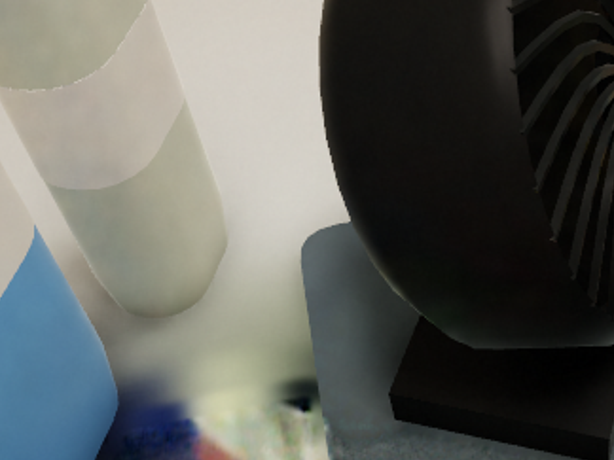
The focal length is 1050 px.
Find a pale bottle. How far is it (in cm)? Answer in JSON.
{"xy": [95, 57], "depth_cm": 24.5}
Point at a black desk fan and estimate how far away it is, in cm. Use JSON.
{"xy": [501, 84], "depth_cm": 18.5}
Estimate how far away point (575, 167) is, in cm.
19.7
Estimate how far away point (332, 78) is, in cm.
20.3
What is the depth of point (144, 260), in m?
0.290
